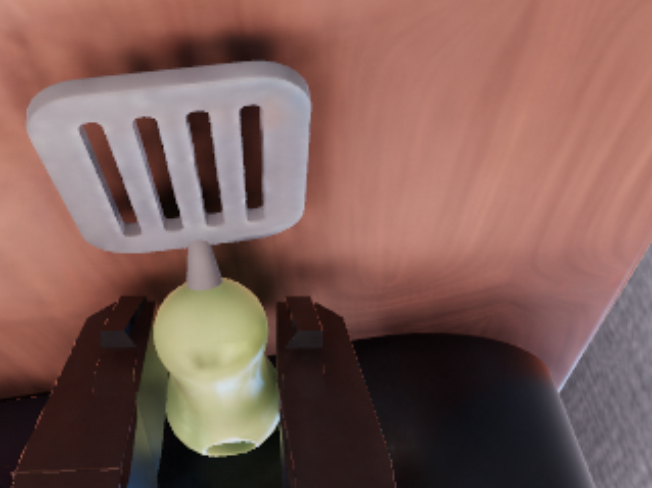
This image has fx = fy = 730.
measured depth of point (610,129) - 118 millimeters.
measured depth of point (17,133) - 96 millimeters.
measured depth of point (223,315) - 111 millimeters.
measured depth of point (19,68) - 87 millimeters.
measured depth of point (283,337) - 117 millimeters.
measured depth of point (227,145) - 88 millimeters.
